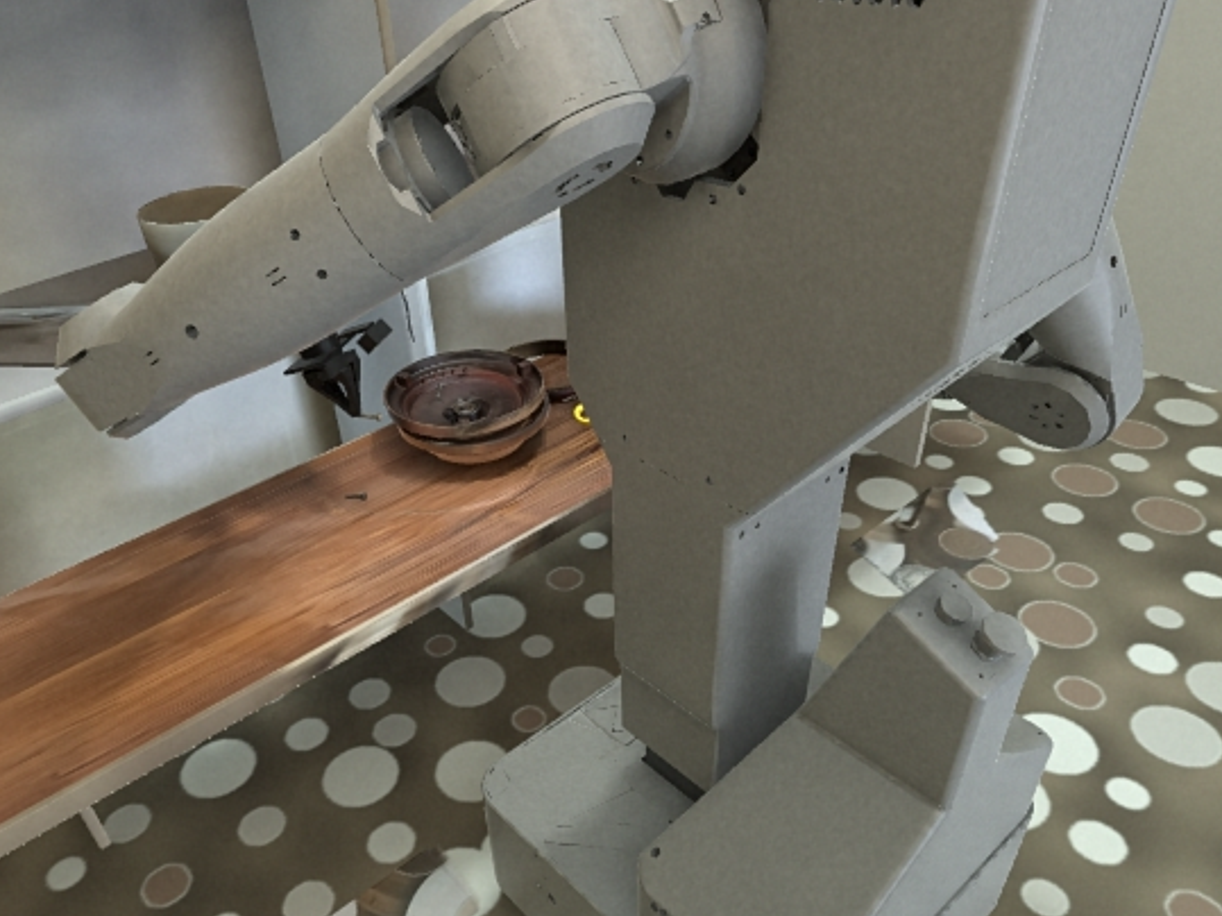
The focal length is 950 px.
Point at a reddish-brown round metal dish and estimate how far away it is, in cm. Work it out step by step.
Location: (511, 379)
Endpoints: (383, 394), (543, 394)
Size in pixels = 543 - 383 = 160 px
Physical size ≈ 24.0 cm
Distance = focal length × physical size / size in pixels = 950 × 24.0 / 160 = 142.5 cm
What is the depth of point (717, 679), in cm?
96.8
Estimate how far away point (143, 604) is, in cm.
115.9
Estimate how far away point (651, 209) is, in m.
0.751
